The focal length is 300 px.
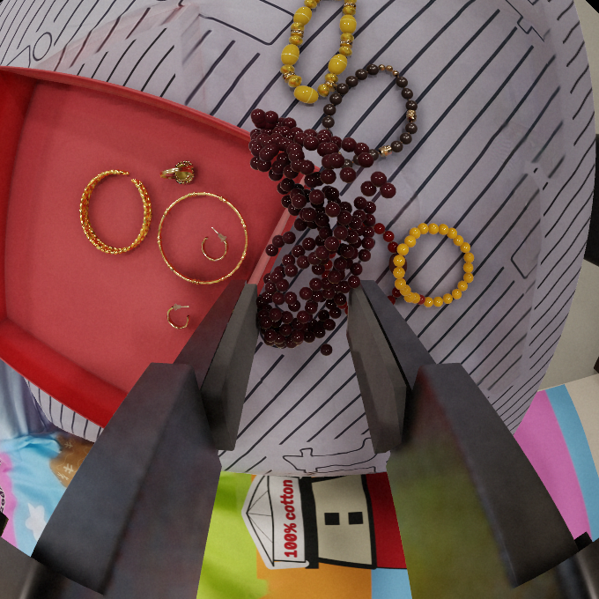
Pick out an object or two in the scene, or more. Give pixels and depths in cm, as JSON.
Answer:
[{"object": "dark brown bead bracelet", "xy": [336, 97], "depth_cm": 14.3}, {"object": "gold ring", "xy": [183, 169], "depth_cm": 14.5}, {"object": "thin gold bangle", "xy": [184, 196], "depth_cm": 16.6}, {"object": "dark red bead strand", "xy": [266, 150], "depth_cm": 5.5}, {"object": "gold cuff bracelet", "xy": [85, 228], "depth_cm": 16.8}, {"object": "yellow oval bead bracelet", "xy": [311, 94], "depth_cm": 14.0}]

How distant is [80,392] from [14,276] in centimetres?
13.2

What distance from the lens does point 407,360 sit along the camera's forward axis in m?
0.045

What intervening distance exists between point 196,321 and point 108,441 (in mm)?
192

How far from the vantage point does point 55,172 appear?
0.508ft

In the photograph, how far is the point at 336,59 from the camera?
0.132 m

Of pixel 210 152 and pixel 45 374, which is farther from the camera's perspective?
pixel 45 374

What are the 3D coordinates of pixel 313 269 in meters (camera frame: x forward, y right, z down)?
(0.069, 0.003, -0.007)

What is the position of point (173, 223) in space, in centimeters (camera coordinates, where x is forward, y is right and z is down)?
(17.7, -8.2, -5.1)

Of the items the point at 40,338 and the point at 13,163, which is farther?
the point at 40,338

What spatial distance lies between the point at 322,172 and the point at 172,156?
5.90 inches

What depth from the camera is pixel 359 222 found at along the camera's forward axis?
6.2cm

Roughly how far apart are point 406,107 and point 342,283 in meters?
0.148

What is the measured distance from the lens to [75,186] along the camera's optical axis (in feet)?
0.529

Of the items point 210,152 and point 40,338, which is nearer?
point 210,152

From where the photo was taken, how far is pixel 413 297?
7.42 inches

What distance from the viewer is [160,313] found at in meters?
0.204

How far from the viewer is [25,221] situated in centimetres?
16.8
